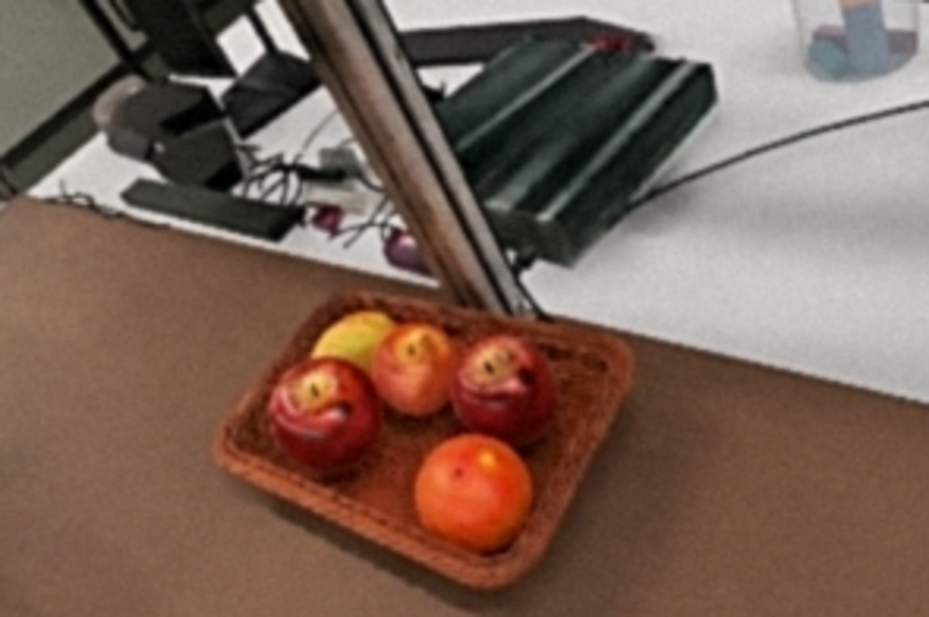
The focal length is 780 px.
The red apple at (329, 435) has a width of 83 mm.
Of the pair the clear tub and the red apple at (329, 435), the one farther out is the clear tub.
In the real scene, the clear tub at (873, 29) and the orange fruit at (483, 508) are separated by 519 mm, point to point.
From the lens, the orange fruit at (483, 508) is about 464 mm away.
